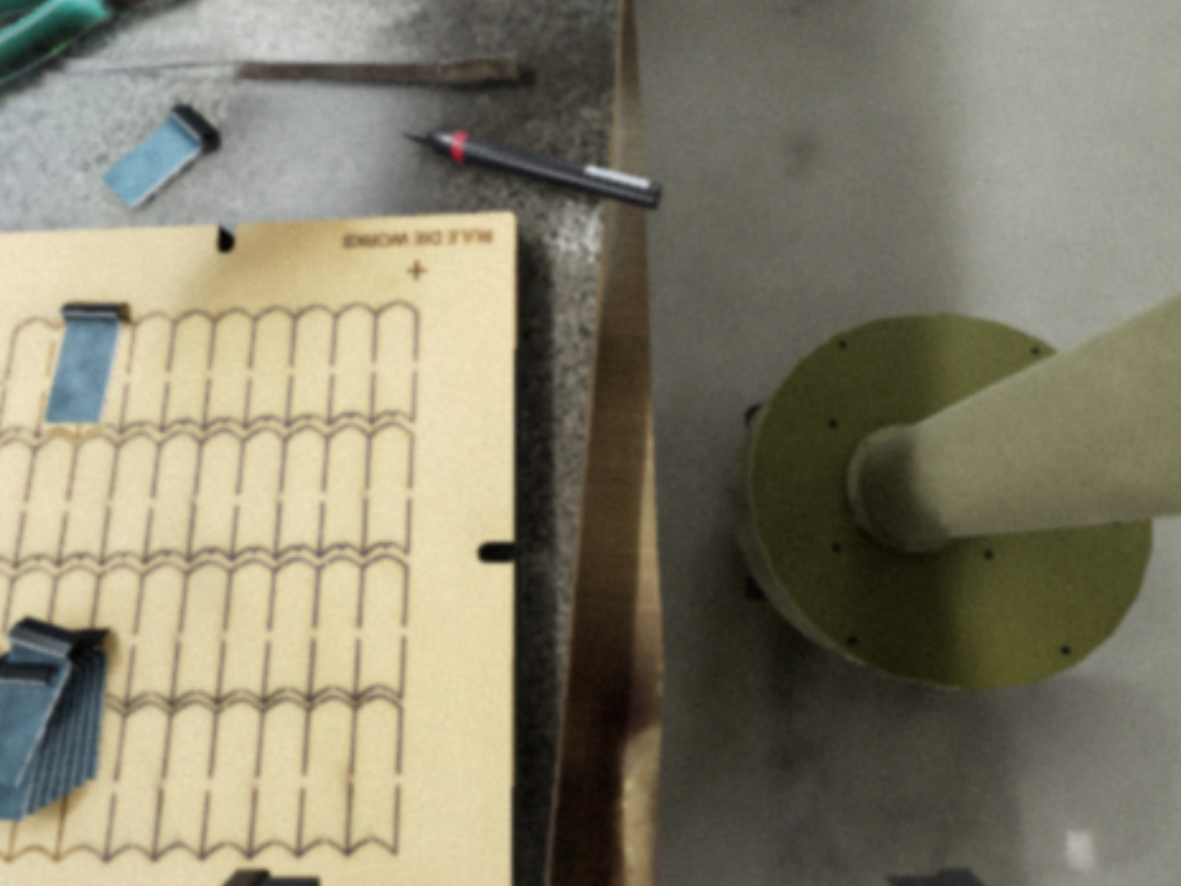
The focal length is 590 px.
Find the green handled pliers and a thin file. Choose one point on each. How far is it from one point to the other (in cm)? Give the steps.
Green handled pliers: pixel (75, 8), depth ≈ 28.8 cm
Thin file: pixel (115, 67), depth ≈ 29.5 cm
Offset in the image plane ≈ 2.8 cm
Depth offset = 29.5 - 28.8 = 0.7 cm
Straight-line distance = √(offset in the image plane² + depth offset²) = √(2.8² + 0.7²) = 2.9 cm
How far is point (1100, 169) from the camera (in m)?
1.375
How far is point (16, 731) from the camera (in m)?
0.206
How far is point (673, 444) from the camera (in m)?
1.270
